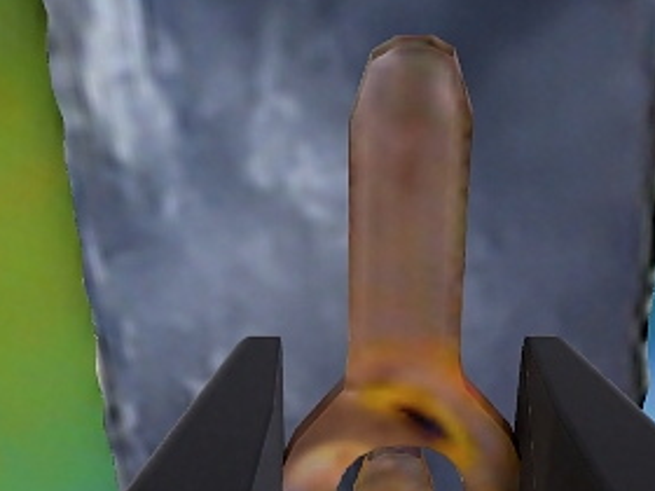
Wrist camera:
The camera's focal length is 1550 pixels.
How far does the camera sit from the spot at (394, 358)?
Answer: 11.6 centimeters
How far does the camera sit from the spot at (76, 45)?
Answer: 13.7 centimeters
How far does the camera sit from the spot at (237, 38)?
Answer: 13.6 centimeters
How far does the camera sit from the spot at (574, 146)?
Answer: 14.3 centimeters
How far does the camera sit from the spot at (373, 410)?
Answer: 11.8 centimeters
How far does the camera sit from the spot at (146, 253)?
Answer: 15.0 centimeters
Estimate depth: the spot at (223, 489).
Answer: 8.7 centimeters
how far away is the spot at (574, 146) from the spot at (146, 253)
Answer: 4.2 centimeters
